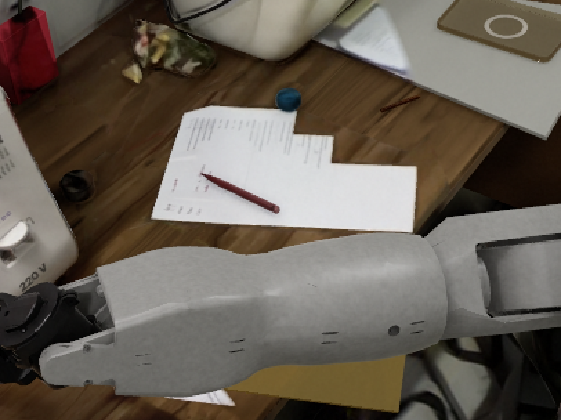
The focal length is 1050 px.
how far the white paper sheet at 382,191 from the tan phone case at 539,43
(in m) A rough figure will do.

0.3m

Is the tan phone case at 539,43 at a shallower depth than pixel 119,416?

no

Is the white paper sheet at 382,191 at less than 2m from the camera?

yes

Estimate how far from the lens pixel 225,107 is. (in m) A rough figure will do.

1.3m

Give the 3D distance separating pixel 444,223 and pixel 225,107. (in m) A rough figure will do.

0.5m

